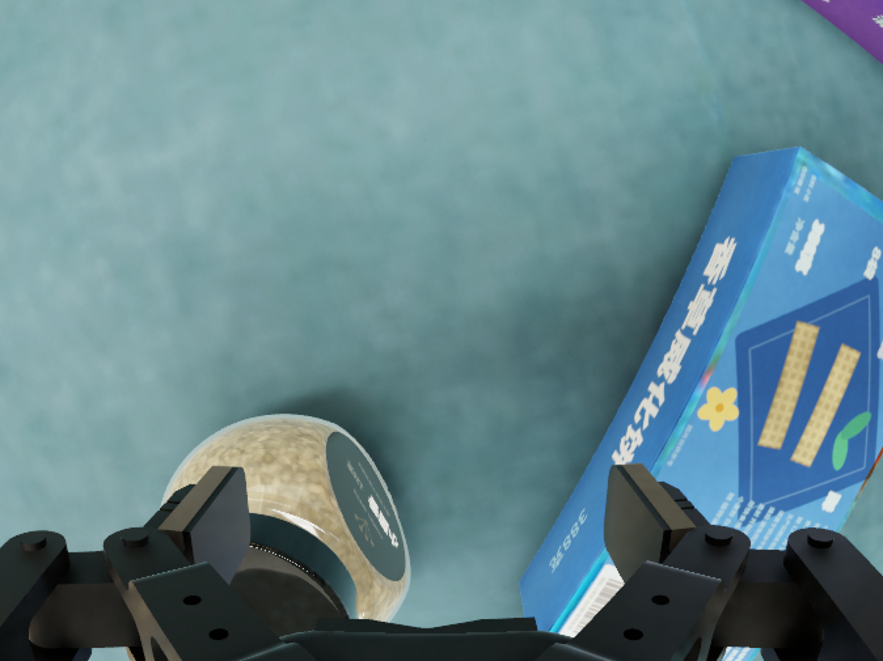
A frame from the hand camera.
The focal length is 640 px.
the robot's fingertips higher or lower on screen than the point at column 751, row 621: higher
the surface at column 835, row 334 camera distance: 191 mm
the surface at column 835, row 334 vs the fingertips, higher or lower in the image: higher
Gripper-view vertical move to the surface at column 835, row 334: up
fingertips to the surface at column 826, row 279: 159 mm
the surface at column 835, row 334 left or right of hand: right
